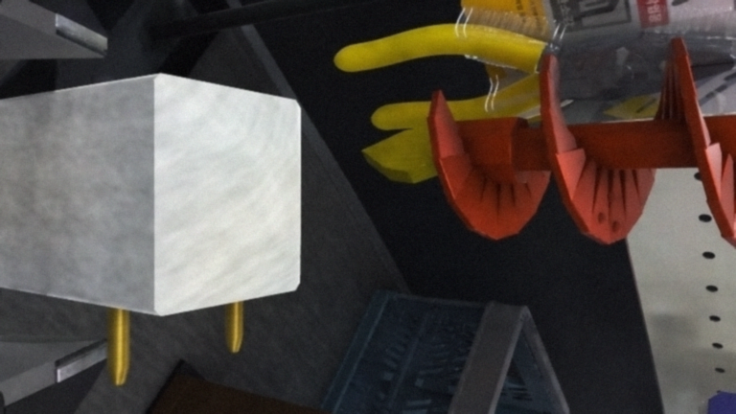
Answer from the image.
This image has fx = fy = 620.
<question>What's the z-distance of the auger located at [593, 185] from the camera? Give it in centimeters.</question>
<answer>19.5</answer>
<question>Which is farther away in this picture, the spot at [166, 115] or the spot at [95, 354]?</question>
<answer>spot at [95, 354]</answer>
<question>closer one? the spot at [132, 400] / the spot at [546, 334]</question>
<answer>spot at [132, 400]</answer>
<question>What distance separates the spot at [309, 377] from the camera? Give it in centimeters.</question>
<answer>53.0</answer>
